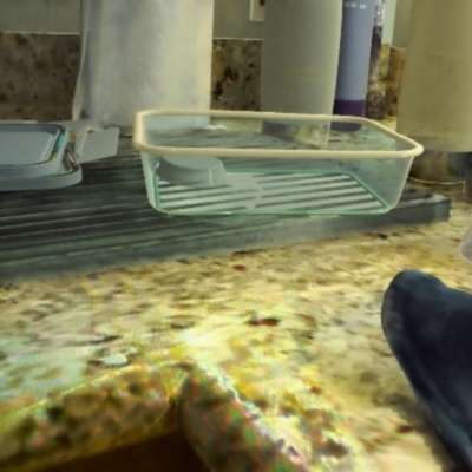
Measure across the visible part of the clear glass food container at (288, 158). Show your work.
Physical size ≈ 18.4 cm
Edges: (143, 162), (411, 162)
Apparent size = 411 - 143 = 268 px
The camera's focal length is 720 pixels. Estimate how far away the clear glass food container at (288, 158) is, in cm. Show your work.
Distance from the camera = focal length · physical size / apparent size = 720 · 18.4 / 268 = 49.4 cm
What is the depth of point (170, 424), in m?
0.313
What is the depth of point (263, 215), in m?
0.502
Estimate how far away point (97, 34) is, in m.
0.781
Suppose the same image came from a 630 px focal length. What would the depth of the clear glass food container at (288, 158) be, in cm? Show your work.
Distance from the camera = focal length · physical size / apparent size = 630 · 18.4 / 268 = 43.3 cm
